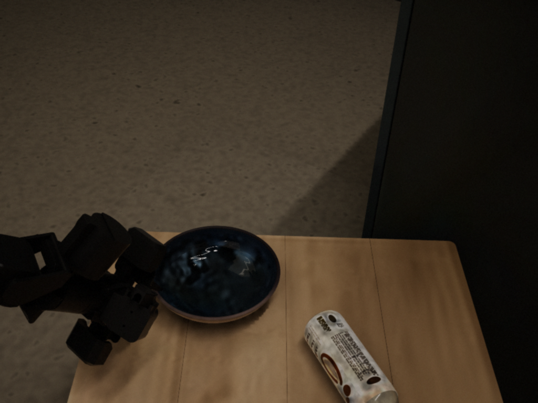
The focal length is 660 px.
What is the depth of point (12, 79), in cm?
246.0
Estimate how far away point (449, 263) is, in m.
1.139
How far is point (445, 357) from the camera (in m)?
0.984
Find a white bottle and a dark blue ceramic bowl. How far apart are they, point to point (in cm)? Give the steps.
White bottle: pixel (341, 358), depth ≈ 90.4 cm
Dark blue ceramic bowl: pixel (209, 263), depth ≈ 110.3 cm
Gap in the image plane ≈ 22.7 cm
Depth gap = 110.3 - 90.4 = 19.9 cm
Straight-line distance = √(gap in the image plane² + depth gap²) = √(22.7² + 19.9²) = 30.2 cm
